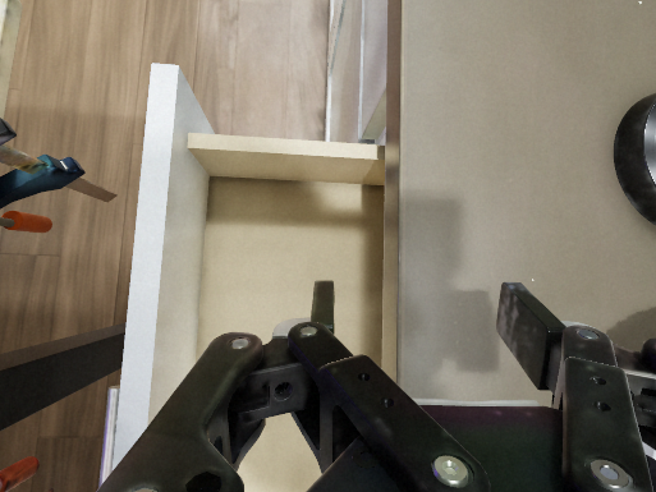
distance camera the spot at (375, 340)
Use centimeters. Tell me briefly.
The spot at (375, 340) appears at a camera distance of 41.1 cm.
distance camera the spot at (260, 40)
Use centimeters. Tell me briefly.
The spot at (260, 40) appears at a camera distance of 121.2 cm.
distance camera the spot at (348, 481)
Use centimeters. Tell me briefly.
The spot at (348, 481) appears at a camera distance of 7.5 cm.
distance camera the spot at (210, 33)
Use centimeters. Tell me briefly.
The spot at (210, 33) appears at a camera distance of 120.0 cm.
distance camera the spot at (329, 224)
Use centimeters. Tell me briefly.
The spot at (329, 224) appears at a camera distance of 41.6 cm.
